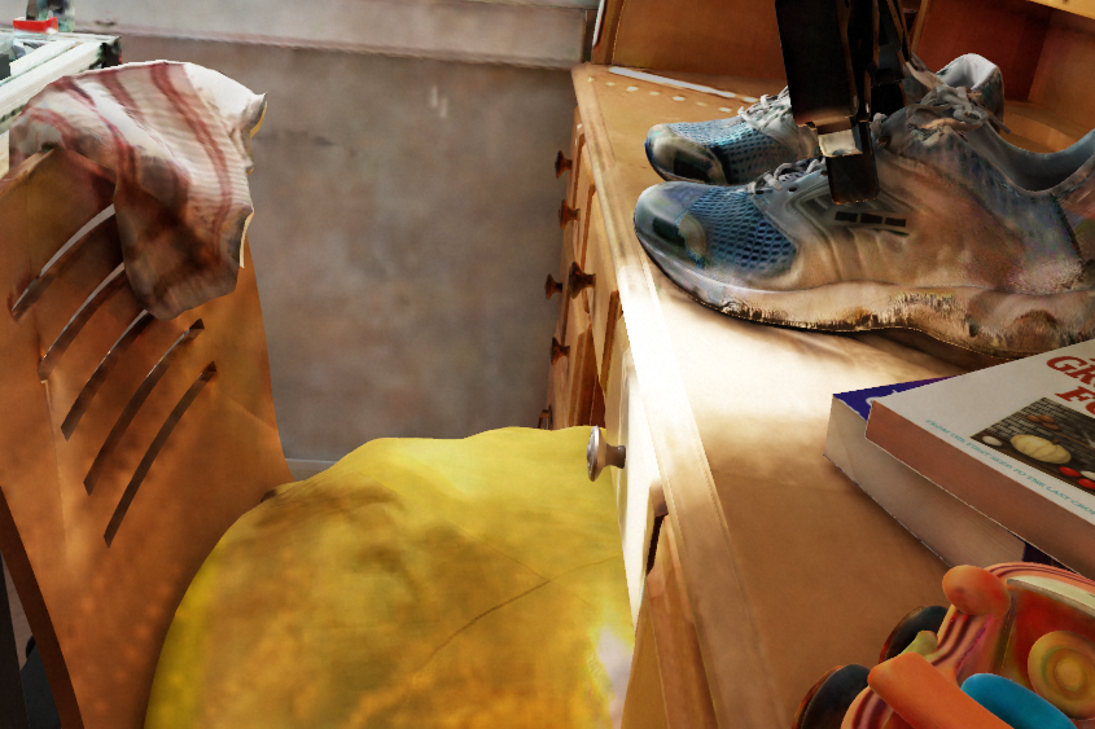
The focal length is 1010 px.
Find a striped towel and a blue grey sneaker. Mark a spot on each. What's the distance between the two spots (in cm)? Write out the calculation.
Striped towel: at (140, 117), depth: about 61.6 cm
Blue grey sneaker: at (914, 249), depth: about 49.0 cm
Offset across the image: about 43.5 cm
Depth offset = 61.6 - 49.0 = 12.6 cm
Total distance = sqrt(offset across the image^2 + depth offset^2) = sqrt(43.5^2 + 12.6^2) = 45.3 cm
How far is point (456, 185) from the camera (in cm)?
133.7
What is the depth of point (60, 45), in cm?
84.2
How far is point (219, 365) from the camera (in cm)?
75.8
